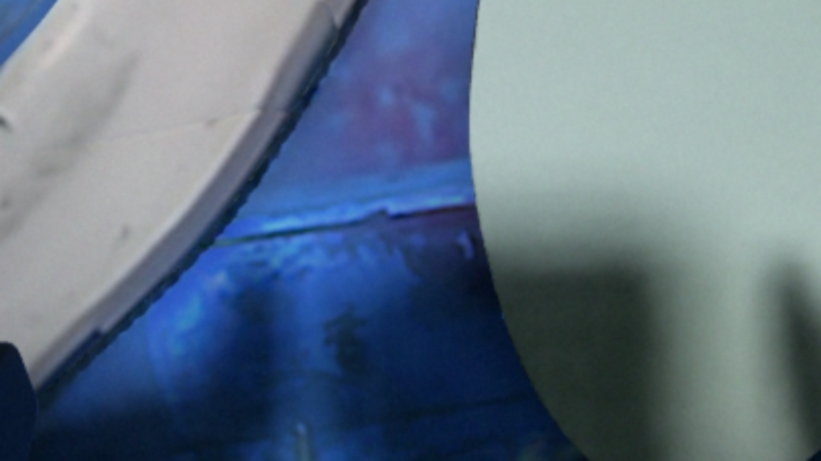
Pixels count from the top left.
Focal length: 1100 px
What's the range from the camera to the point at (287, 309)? About 218 millimeters.
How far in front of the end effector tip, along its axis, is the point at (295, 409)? About 73 millimeters.
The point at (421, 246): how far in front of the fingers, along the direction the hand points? About 90 millimeters.
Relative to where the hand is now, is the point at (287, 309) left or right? Left.
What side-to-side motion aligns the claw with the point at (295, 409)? Left: 39 millimeters.
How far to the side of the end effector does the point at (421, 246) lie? Left: 14 millimeters.
